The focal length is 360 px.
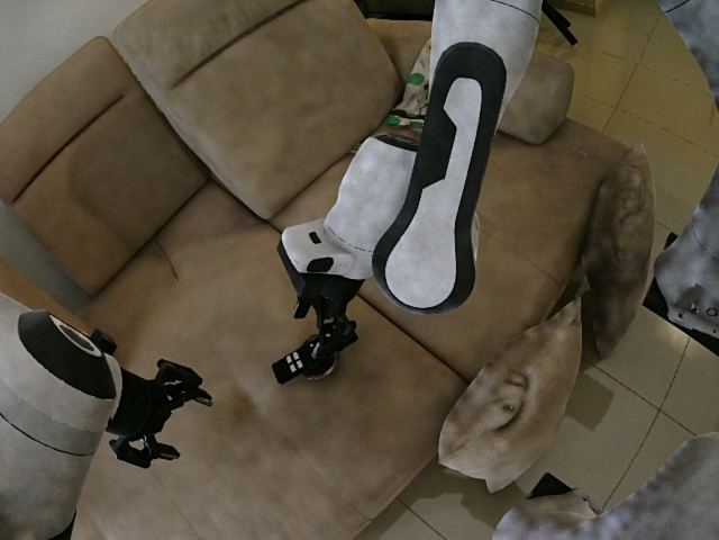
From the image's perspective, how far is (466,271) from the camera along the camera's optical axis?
12.33 inches

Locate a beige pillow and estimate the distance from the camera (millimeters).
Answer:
[533,399], 400 millimeters

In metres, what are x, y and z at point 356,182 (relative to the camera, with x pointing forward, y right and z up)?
(0.392, -0.003, 0.095)

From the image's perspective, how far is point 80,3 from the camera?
2.191ft

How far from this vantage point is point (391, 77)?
940 mm

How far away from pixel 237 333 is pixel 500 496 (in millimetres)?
745

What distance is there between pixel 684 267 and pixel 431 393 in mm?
472

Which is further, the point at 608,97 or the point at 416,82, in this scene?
the point at 608,97

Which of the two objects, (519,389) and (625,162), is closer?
(519,389)

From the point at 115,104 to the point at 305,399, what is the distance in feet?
3.153

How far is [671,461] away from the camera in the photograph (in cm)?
13.8

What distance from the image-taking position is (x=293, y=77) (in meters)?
0.781

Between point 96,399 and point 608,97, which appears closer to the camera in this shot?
point 96,399

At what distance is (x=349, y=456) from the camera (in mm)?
554

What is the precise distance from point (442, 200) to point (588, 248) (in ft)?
1.714

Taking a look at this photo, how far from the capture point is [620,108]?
129.1 centimetres

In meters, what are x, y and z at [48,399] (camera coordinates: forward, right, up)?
(0.152, -0.185, -0.077)

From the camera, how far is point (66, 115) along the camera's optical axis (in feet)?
2.366
